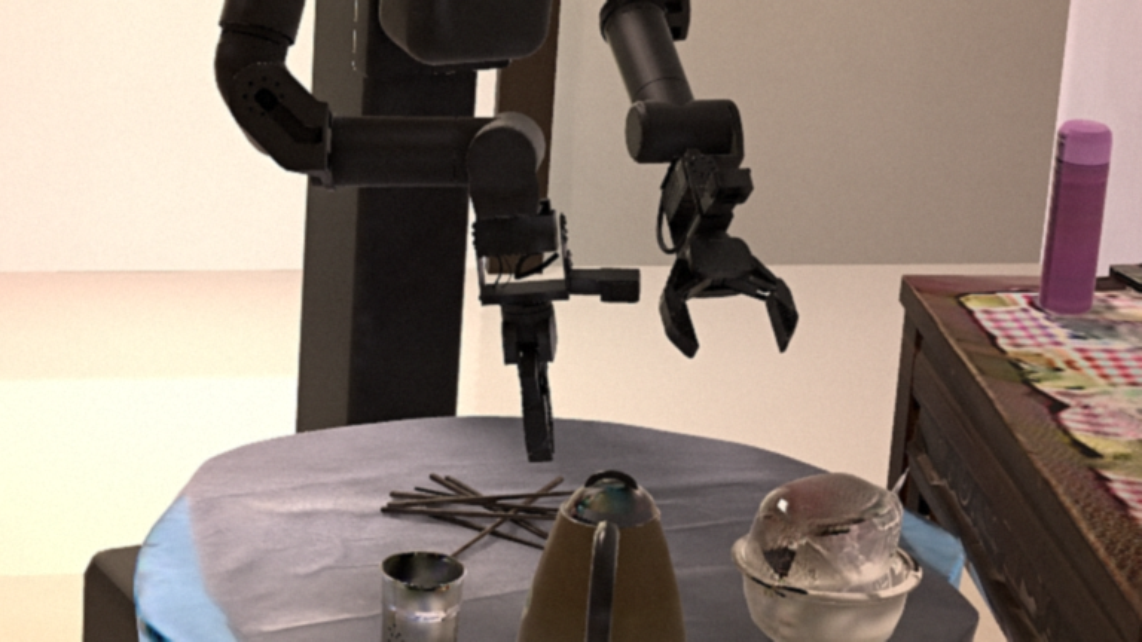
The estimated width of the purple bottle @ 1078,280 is 0.06 metres.
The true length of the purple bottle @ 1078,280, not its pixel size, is 0.16 metres.
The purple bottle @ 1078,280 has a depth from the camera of 4.11 metres.
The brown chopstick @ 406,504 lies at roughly 3.96 metres from the camera.
